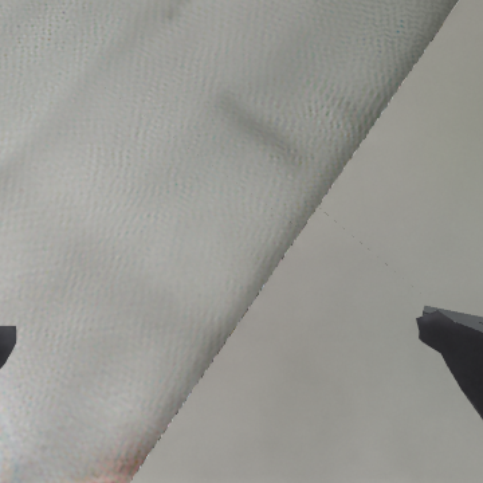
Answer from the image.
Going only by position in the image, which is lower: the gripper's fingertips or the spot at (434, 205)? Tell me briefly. The gripper's fingertips are lower in the image.
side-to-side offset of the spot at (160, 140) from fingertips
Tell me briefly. From here, 1.7cm to the left.
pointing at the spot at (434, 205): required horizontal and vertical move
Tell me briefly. Move 7.3cm to the right and 0.8cm up.
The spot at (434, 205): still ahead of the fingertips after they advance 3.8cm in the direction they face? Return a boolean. true
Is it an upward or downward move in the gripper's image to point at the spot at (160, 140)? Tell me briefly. Up, in its own frame.
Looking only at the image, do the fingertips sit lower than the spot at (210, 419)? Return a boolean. False.
